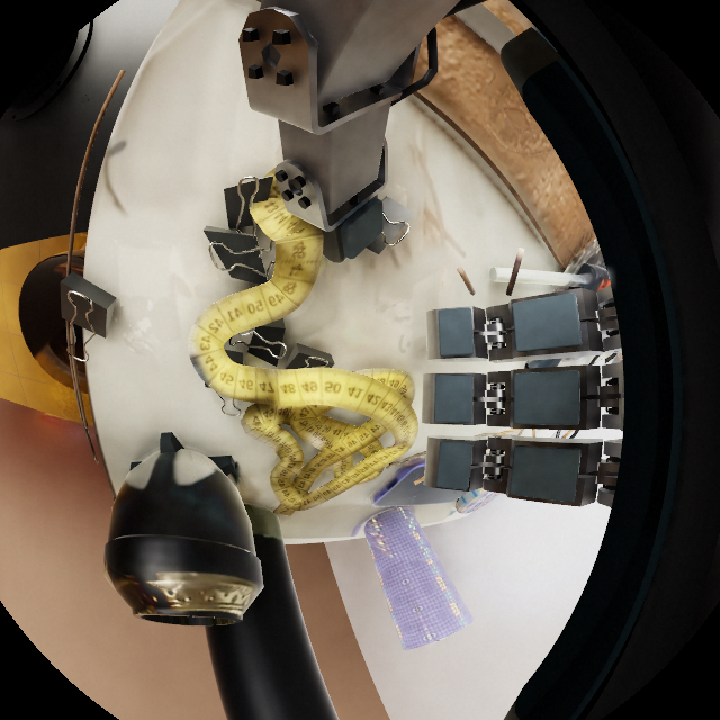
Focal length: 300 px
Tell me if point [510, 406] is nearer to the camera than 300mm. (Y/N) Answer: Y
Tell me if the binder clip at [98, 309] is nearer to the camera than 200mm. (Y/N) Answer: Y
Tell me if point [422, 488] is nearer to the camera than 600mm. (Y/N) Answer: Y
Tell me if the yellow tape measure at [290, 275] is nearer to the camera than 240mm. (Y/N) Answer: Y
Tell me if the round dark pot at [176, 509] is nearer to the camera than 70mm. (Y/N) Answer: N
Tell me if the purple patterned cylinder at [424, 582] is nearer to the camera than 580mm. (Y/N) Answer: Y
